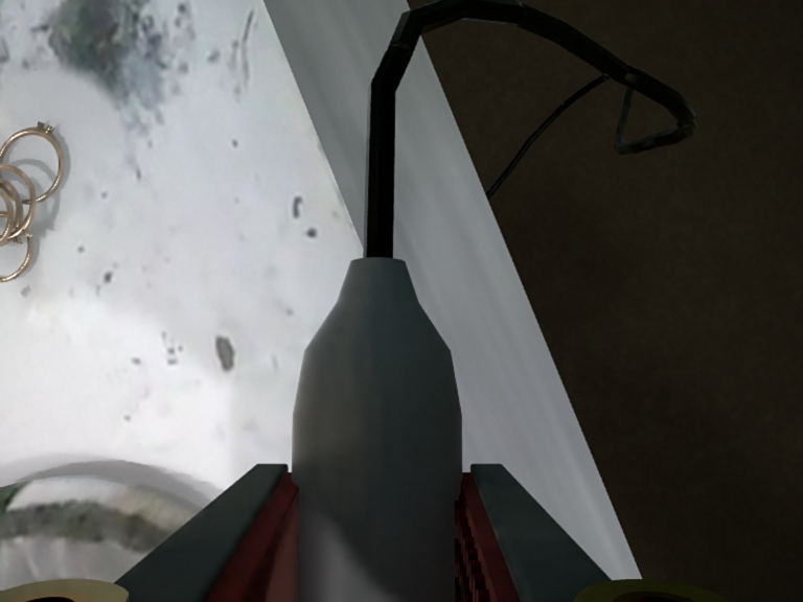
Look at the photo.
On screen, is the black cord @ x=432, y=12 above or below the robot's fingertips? Above.
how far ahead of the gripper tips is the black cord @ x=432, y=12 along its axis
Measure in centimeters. 1.7 centimeters.
